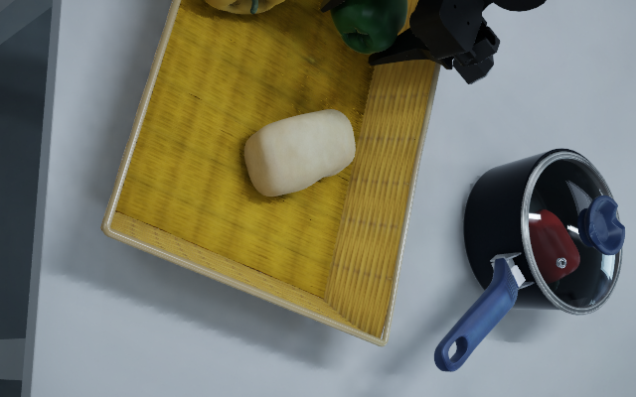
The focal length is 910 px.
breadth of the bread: 6.2 centimeters.
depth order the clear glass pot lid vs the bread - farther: The clear glass pot lid.
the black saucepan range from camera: 91.3 centimeters.
